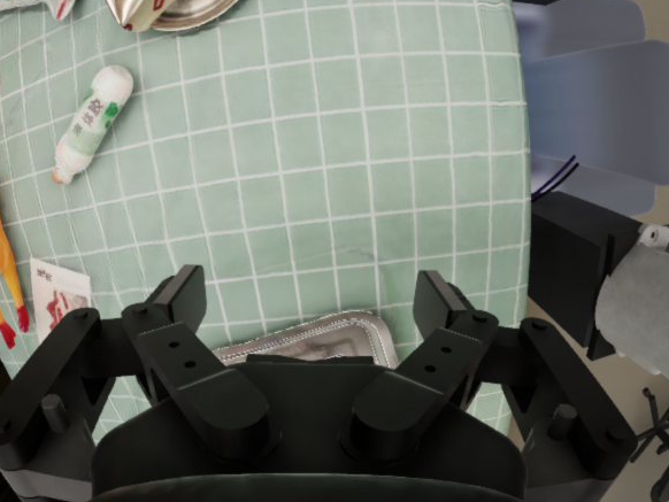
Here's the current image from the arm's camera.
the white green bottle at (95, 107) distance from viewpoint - 10.3 inches.
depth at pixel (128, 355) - 3.8 inches.
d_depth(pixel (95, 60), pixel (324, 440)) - 8.3 inches.
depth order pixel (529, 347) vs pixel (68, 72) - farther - Pixel (68, 72).
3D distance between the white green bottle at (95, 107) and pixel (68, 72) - 3.1 inches.
